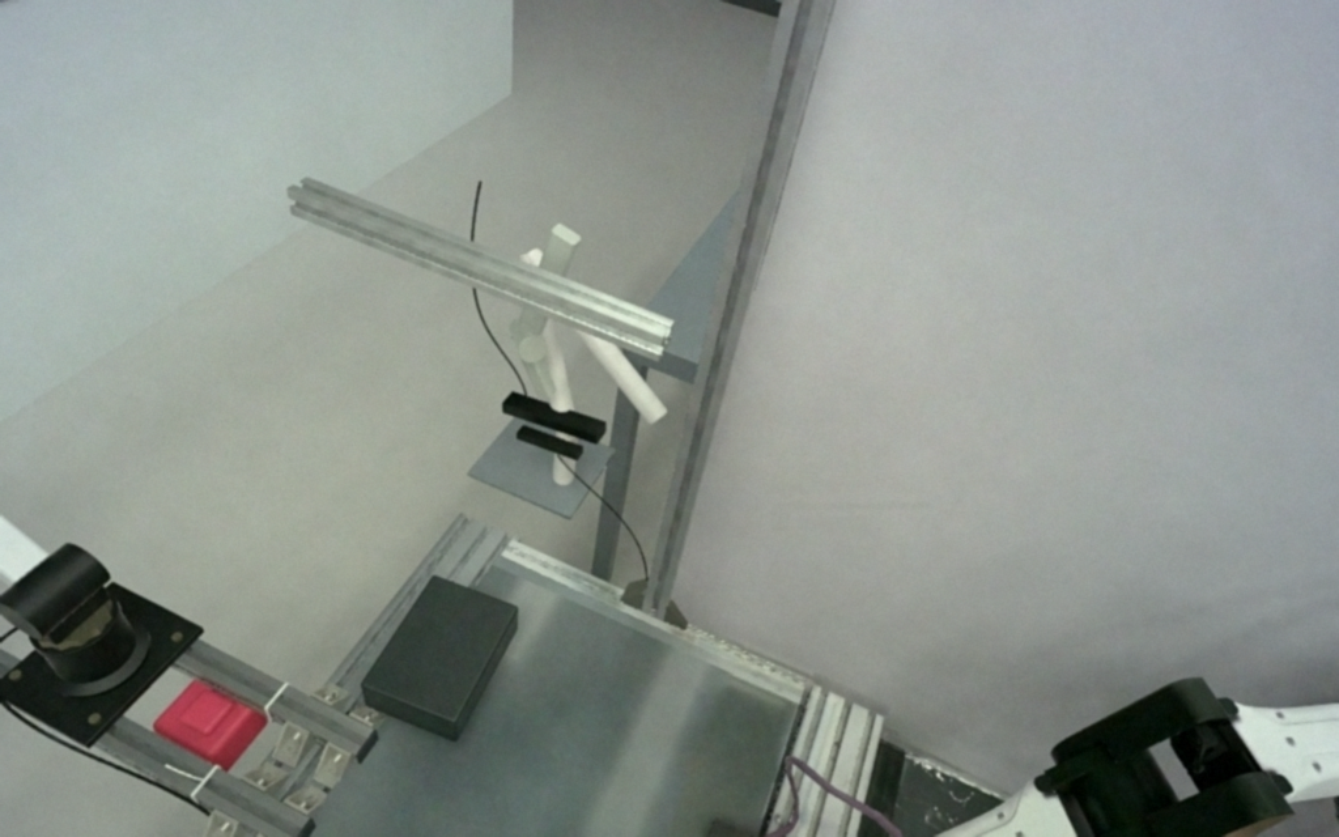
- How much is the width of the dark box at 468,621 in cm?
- Looks like 11.6 centimetres.
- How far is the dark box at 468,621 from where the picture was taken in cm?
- The camera is 90.5 centimetres from the dark box at 468,621.
